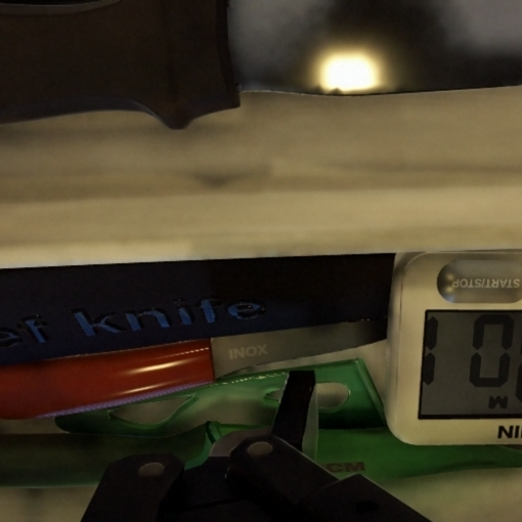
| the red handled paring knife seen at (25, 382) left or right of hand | Left. |
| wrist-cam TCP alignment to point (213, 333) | Left by 7.6 cm; up by 0.9 cm. |
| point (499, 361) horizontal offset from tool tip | Right by 0.9 cm. |
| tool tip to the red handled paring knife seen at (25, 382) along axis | 0.6 cm. |
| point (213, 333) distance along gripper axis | 1.4 cm. |
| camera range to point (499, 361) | 17.7 cm. |
